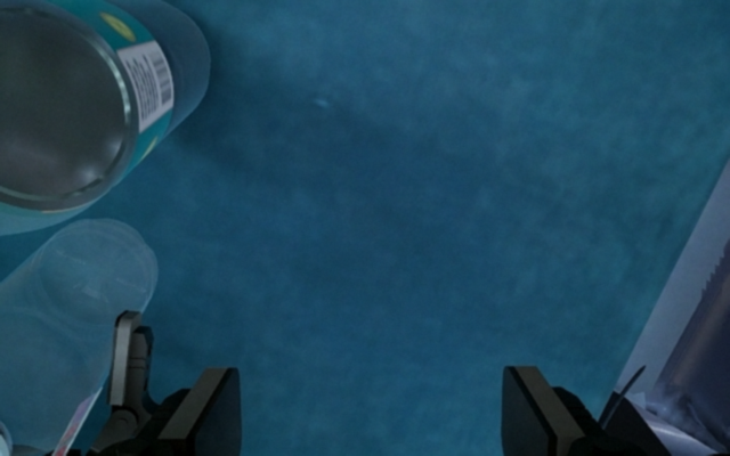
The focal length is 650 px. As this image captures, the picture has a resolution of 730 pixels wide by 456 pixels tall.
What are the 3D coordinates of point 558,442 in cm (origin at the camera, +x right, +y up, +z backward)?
(3.4, -3.8, -11.4)

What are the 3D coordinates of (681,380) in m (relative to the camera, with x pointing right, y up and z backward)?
(0.285, -0.137, -0.587)

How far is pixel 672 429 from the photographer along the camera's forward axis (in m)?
0.853

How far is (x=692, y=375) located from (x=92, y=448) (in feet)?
1.654

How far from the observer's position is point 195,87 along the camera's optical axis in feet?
0.910

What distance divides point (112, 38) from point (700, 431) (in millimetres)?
596

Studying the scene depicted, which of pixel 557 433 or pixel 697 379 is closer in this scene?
pixel 557 433

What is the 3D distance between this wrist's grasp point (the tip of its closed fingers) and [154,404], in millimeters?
181

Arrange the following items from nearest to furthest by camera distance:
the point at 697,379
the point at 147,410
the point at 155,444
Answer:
the point at 155,444 → the point at 147,410 → the point at 697,379

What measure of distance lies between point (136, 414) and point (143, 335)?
0.034 metres

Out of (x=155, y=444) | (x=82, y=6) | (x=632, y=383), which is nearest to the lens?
(x=155, y=444)

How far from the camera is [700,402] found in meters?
0.560

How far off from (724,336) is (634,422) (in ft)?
0.754

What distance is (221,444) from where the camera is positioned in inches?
5.28

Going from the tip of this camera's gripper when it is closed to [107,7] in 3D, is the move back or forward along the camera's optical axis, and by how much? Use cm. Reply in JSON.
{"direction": "forward", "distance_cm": 5.9}

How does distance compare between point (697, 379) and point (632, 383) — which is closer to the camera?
point (697, 379)

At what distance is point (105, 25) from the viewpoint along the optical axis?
0.612 feet

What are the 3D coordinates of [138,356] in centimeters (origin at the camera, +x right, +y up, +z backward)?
(-9.9, -5.6, -28.5)

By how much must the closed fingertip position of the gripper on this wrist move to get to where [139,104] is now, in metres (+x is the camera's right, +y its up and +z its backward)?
(-0.065, 0.077, -0.034)

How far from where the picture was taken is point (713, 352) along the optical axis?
562 millimetres

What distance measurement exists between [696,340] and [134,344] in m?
0.497

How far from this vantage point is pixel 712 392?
0.550m

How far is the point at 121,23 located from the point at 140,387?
158 millimetres

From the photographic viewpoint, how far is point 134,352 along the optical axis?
0.932ft

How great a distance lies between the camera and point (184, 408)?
126mm

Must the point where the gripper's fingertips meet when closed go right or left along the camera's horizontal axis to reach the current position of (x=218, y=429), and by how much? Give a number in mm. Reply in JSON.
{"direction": "left", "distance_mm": 31}

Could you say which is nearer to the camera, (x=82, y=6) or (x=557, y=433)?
(x=557, y=433)
